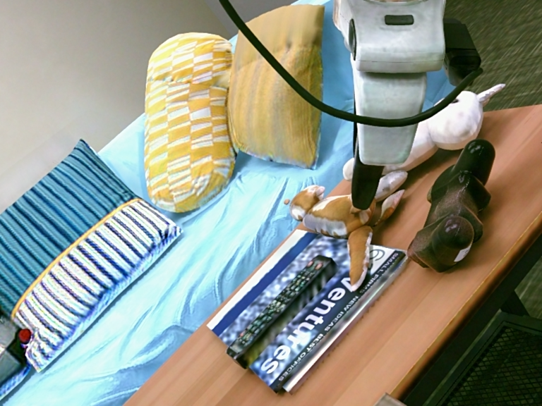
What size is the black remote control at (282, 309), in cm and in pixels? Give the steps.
True size ≈ 16.7 cm
Edges: (234, 361), (331, 258)
Size in the image = √((331 − 234)² + (361 − 258)²) = 141 px
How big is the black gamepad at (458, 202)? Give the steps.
True size ≈ 15.2 cm
Edges: (434, 270), (481, 138)
Size in the image = √((481 − 434)² + (270 − 138)²) = 140 px
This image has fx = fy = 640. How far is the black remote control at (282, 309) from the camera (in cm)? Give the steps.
Depth = focal length × true size ÷ size in the image = 640 × 16.7 ÷ 141 = 75.8 cm
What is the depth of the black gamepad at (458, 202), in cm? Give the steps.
Depth = focal length × true size ÷ size in the image = 640 × 15.2 ÷ 140 = 69.5 cm
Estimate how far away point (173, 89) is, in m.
1.819
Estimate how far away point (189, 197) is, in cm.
162.7
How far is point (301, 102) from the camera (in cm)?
127.0
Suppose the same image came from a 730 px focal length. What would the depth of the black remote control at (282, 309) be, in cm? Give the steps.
Depth = focal length × true size ÷ size in the image = 730 × 16.7 ÷ 141 = 86.5 cm
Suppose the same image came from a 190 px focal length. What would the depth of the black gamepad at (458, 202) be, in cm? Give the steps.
Depth = focal length × true size ÷ size in the image = 190 × 15.2 ÷ 140 = 20.6 cm
